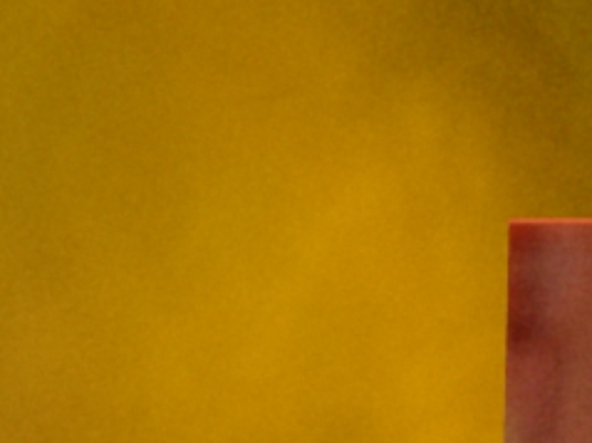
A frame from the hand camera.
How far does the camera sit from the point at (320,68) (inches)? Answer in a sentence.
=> It's roughly 5.6 inches from the lens.
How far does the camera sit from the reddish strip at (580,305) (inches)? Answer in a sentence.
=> It's roughly 3.3 inches from the lens.
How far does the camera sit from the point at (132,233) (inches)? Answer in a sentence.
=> It's roughly 5.1 inches from the lens.
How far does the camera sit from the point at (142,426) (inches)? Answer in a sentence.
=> It's roughly 5.3 inches from the lens.
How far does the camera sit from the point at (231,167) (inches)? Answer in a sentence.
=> It's roughly 5.4 inches from the lens.
